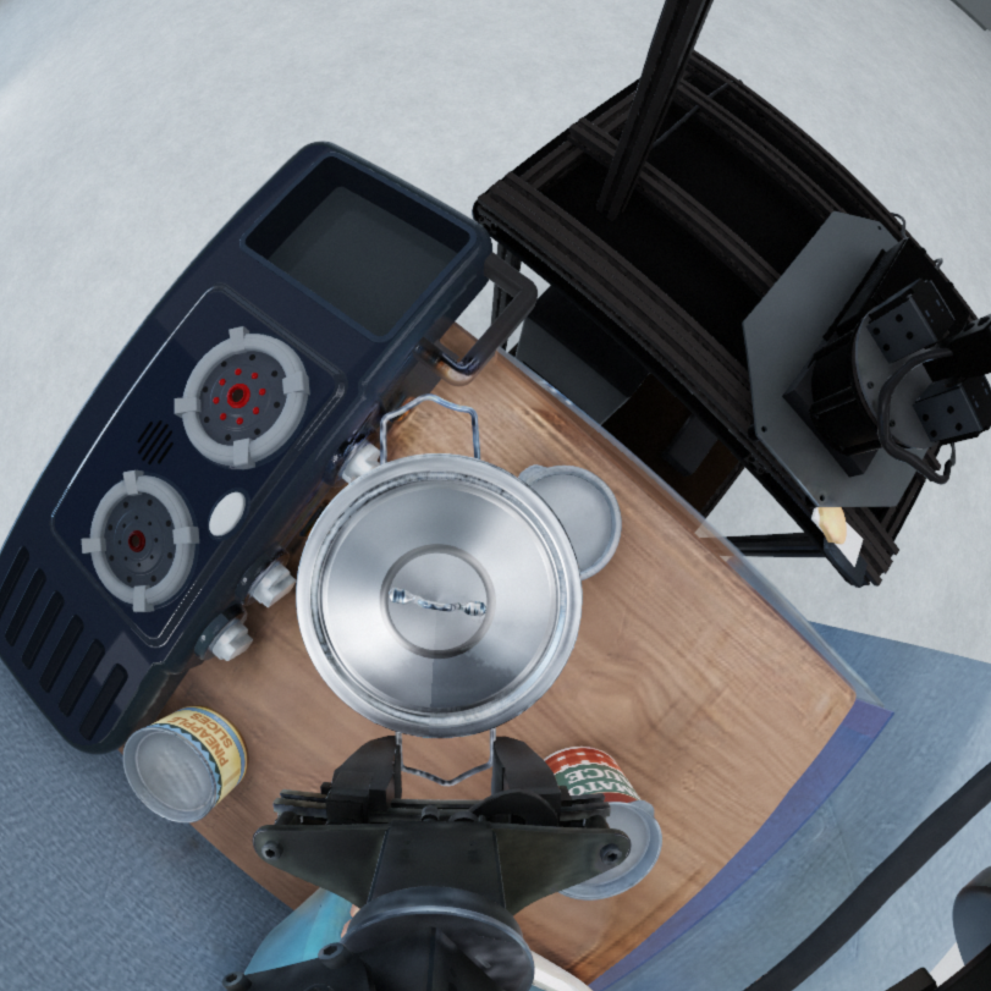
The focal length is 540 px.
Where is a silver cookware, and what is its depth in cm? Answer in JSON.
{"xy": [406, 618], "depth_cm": 17.9}
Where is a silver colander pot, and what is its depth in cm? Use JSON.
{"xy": [400, 411], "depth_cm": 19.3}
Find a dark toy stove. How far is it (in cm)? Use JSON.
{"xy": [277, 334], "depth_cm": 30.5}
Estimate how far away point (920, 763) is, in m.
0.273
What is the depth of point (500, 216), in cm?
39.6
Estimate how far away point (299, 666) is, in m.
0.321
